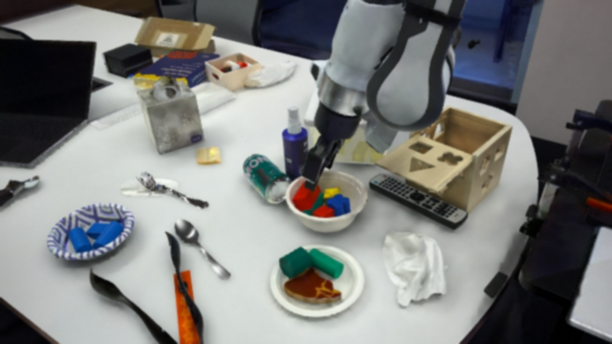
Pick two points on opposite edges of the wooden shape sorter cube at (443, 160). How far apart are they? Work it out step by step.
True span ≈ 18.4 cm
Edge pixels: (427, 192), (468, 111)
Apparent span = √((468 - 427)² + (192 - 111)²) = 91 px
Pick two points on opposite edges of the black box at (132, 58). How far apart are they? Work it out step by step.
True span ≈ 16.4 cm
Edge pixels: (106, 69), (150, 52)
Apparent span = √((150 - 106)² + (69 - 52)²) = 47 px
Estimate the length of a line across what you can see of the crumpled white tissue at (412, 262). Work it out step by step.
True span ≈ 9.5 cm
Edge pixels: (387, 270), (441, 255)
Apparent span = √((441 - 387)² + (270 - 255)²) = 56 px
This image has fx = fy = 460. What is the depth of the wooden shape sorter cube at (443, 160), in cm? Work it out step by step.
Depth = focal length · true span / apparent span = 460 · 18.4 / 91 = 93.0 cm
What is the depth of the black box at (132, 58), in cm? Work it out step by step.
Depth = focal length · true span / apparent span = 460 · 16.4 / 47 = 160.5 cm
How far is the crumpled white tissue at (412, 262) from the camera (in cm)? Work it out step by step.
Depth = focal length · true span / apparent span = 460 · 9.5 / 56 = 78.0 cm
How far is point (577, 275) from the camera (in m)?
0.559
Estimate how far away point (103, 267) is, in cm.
81.1
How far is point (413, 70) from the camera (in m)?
0.540
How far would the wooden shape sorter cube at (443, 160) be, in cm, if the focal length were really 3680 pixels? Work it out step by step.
Depth = focal length · true span / apparent span = 3680 · 18.4 / 91 = 744.1 cm
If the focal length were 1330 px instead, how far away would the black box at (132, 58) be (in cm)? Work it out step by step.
Depth = focal length · true span / apparent span = 1330 · 16.4 / 47 = 464.1 cm
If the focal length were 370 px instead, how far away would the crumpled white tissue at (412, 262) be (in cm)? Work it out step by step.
Depth = focal length · true span / apparent span = 370 · 9.5 / 56 = 62.8 cm
